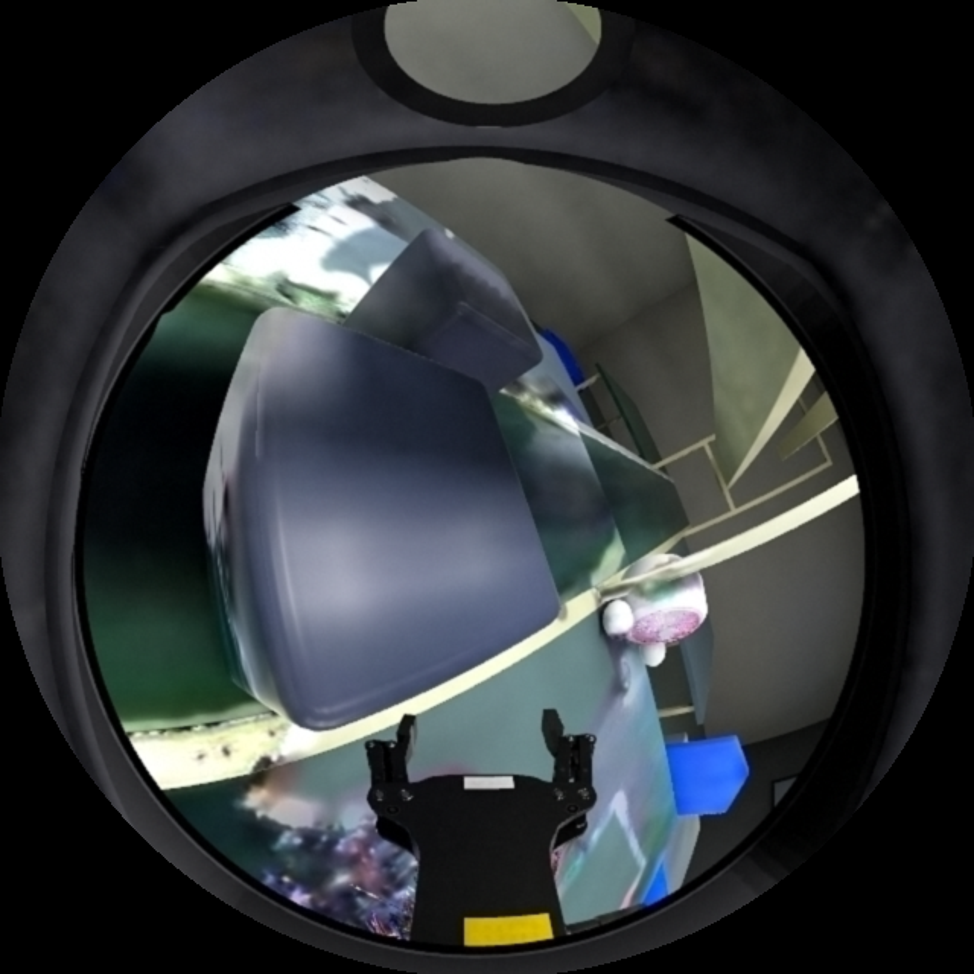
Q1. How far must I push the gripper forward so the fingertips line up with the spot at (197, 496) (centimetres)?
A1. 4.6

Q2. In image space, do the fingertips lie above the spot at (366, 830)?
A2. yes

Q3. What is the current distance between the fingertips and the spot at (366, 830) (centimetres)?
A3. 17.8

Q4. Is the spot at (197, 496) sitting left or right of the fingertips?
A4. left

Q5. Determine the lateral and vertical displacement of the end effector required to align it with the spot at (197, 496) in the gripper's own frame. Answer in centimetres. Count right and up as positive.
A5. -22.4, 12.7

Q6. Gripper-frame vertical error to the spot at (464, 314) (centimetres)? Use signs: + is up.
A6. 28.3

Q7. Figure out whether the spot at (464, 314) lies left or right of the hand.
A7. left

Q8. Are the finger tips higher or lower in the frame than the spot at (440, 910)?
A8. higher

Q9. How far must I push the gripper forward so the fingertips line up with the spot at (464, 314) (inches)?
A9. 3.9

